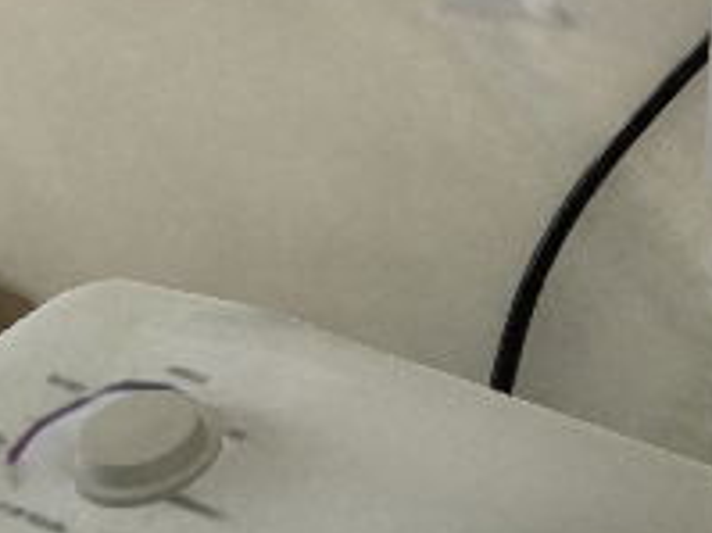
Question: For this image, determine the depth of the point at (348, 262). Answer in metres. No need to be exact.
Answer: 1.4 metres.

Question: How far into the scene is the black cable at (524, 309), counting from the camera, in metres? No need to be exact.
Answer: 1.4 metres.

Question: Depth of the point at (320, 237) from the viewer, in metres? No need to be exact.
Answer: 1.5 metres.

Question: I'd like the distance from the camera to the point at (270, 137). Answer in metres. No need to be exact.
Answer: 1.5 metres.

